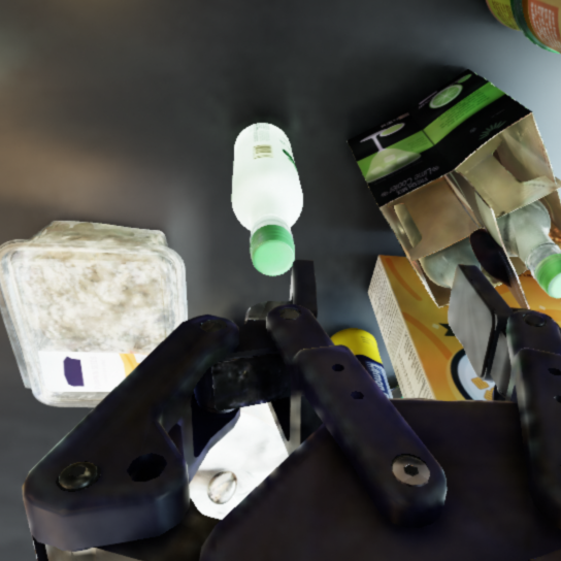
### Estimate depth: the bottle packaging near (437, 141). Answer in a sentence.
That's 35.1 cm.

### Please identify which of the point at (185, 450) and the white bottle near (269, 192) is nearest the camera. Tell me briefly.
The point at (185, 450), I think.

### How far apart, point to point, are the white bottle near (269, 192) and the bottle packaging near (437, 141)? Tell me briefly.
About 13.0 cm apart.

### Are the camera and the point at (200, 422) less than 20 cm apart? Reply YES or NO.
YES.

